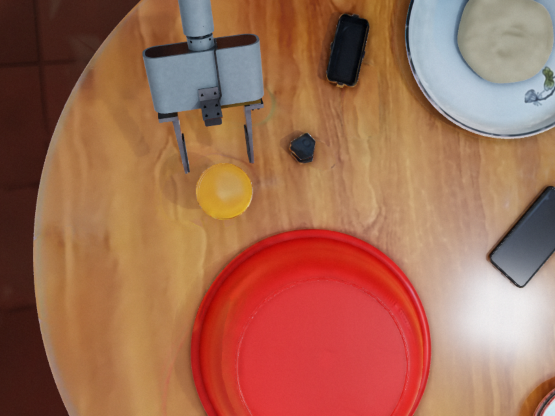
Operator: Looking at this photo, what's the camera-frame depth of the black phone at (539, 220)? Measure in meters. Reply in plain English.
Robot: It's about 1.27 metres away.
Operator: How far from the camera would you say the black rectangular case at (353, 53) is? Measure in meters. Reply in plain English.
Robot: That's 1.26 metres.
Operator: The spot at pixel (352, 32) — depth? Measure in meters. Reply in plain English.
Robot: The depth is 1.26 metres.
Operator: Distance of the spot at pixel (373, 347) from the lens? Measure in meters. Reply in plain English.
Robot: It's about 1.13 metres away.
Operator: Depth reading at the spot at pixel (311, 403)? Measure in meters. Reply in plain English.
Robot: 1.12 metres from the camera.
